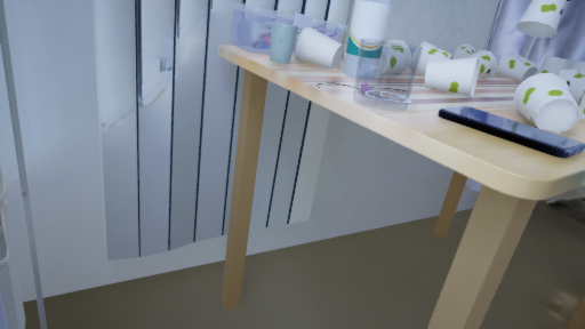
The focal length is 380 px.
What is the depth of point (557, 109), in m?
0.52
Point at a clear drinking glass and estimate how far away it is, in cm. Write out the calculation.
Position in the image: (375, 69)
Edges: (356, 72), (414, 79)
Span in pixels = √((414 − 356)² + (79 − 72)²) = 58 px
True span ≈ 7.4 cm
Depth = focal length × true span ÷ span in pixels = 380 × 7.4 ÷ 58 = 48.5 cm
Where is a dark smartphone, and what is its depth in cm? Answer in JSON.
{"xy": [472, 117], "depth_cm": 48.4}
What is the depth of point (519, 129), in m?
0.46
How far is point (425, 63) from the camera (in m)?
0.84
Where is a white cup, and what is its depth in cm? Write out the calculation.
Position in the image: (327, 53)
Edges: (315, 65), (323, 34)
Span in pixels = √((323 − 315)² + (65 − 34)²) = 32 px
True span ≈ 6.1 cm
Depth = focal length × true span ÷ span in pixels = 380 × 6.1 ÷ 32 = 72.4 cm
